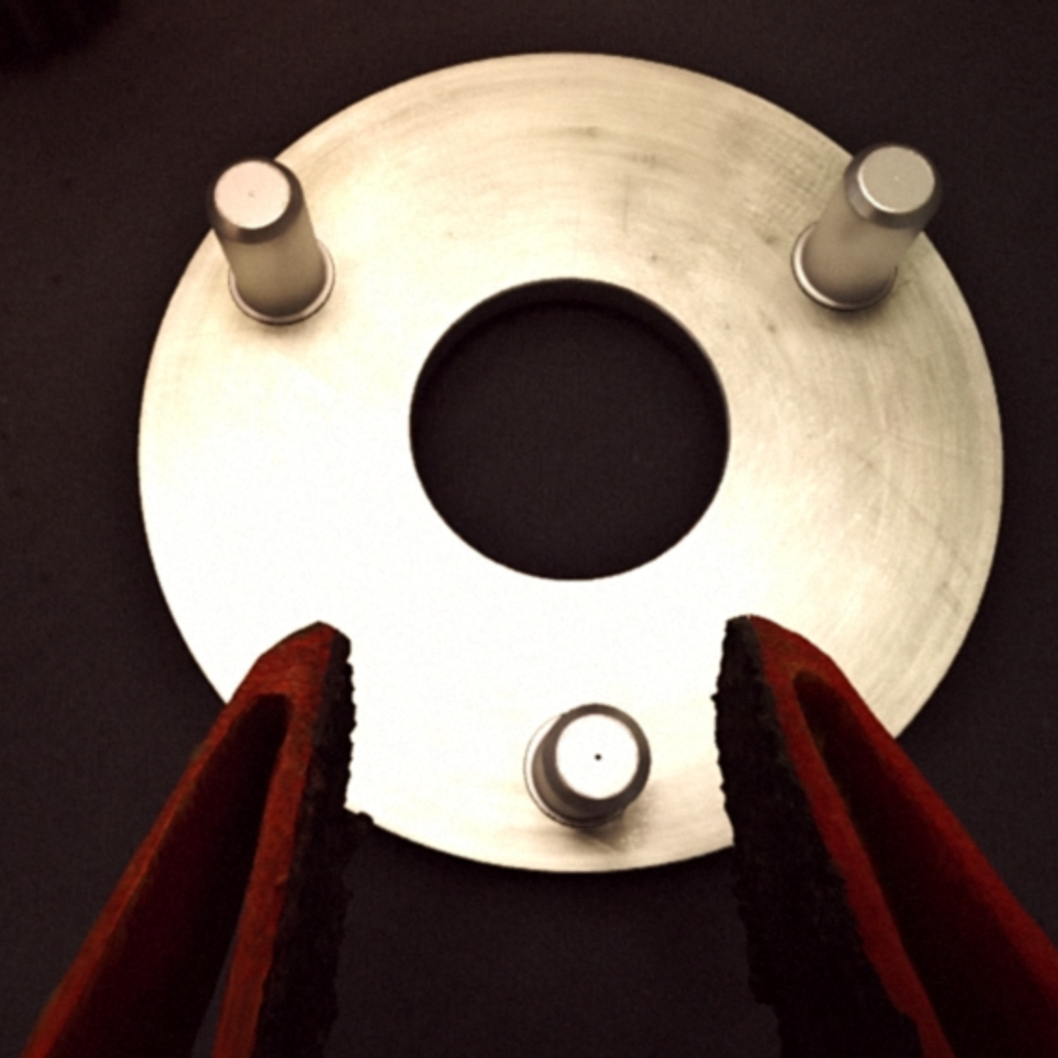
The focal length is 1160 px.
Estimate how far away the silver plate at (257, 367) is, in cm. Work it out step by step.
Actual span ~ 13.6 cm
Edge pixels: (138, 462), (1003, 462)
Span in the image = 1003 - 138 = 865 px
Distance from the camera = focal length * actual span / span in the image = 1160 * 13.6 / 865 = 18.2 cm
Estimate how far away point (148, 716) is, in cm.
18.1
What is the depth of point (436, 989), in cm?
17.1
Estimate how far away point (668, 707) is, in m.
0.173
